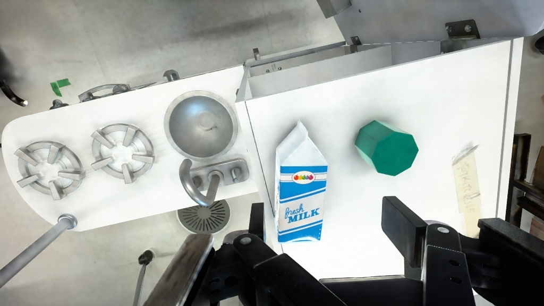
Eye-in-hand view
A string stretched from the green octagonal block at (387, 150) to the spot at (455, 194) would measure 129 mm.
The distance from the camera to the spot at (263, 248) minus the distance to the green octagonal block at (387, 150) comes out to -116 mm.
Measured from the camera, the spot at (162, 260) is 1285 mm away.
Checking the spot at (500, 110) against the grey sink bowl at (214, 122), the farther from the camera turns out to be the grey sink bowl at (214, 122).
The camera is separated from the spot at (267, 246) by 110 mm.
